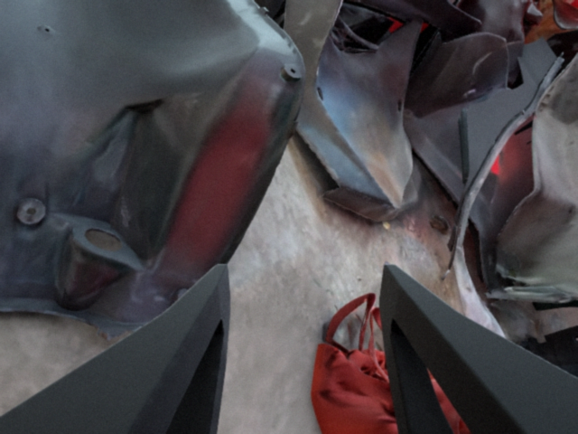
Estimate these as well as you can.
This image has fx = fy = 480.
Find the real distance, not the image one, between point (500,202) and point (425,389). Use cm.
approx. 85.9 cm

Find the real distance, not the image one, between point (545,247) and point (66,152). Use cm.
approx. 79.4 cm

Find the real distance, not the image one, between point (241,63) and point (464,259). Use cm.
approx. 63.4 cm

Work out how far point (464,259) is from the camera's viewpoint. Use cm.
approx. 85.7 cm

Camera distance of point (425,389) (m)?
approx. 0.108 m

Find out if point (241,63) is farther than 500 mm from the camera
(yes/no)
no

